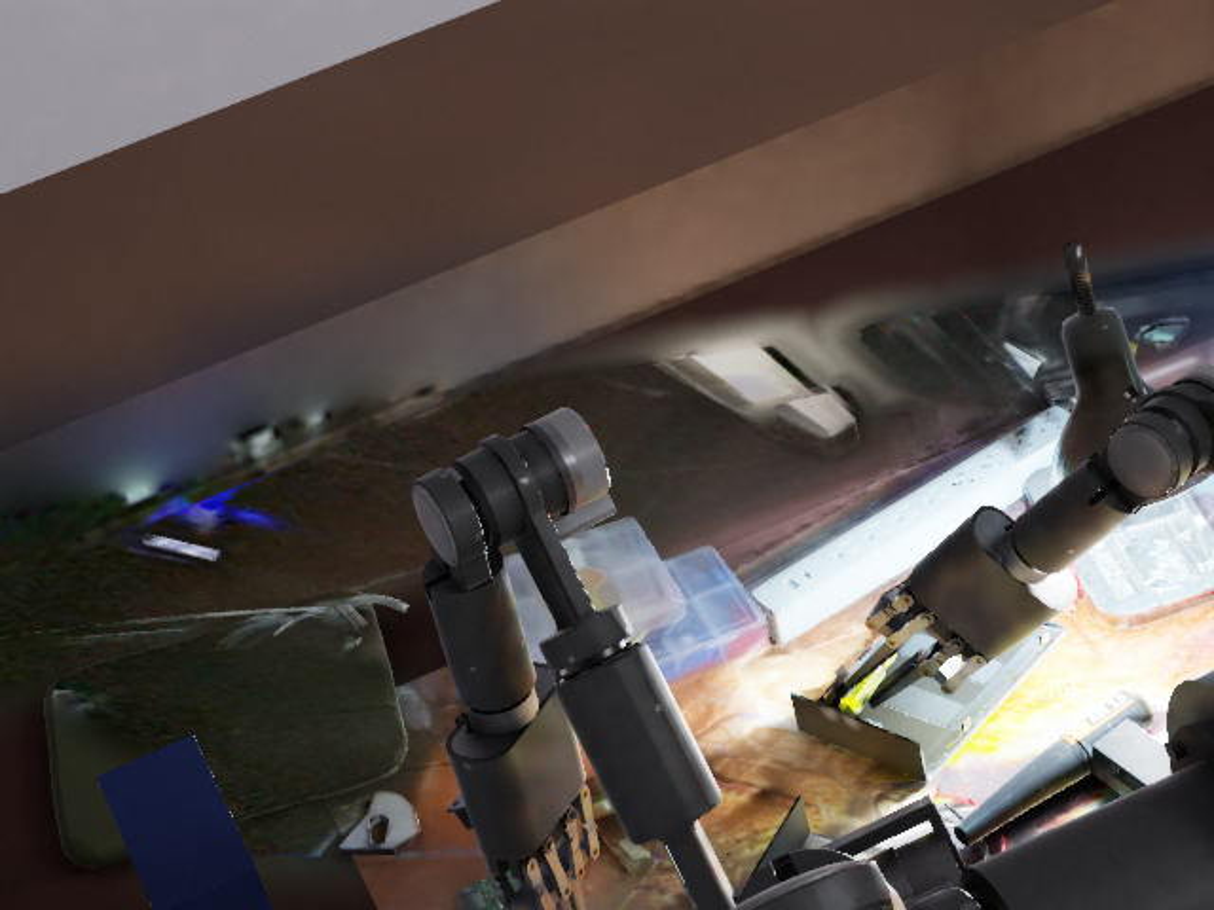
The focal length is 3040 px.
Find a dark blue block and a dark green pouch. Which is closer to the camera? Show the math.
Dark blue block: at (181, 846), depth ≈ 202.8 cm
Dark green pouch: at (315, 666), depth ≈ 241.0 cm
Comparison: 202.8 < 241.0
Answer: dark blue block
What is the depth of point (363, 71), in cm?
297.8
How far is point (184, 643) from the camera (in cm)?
246.9
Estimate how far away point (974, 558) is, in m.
2.093
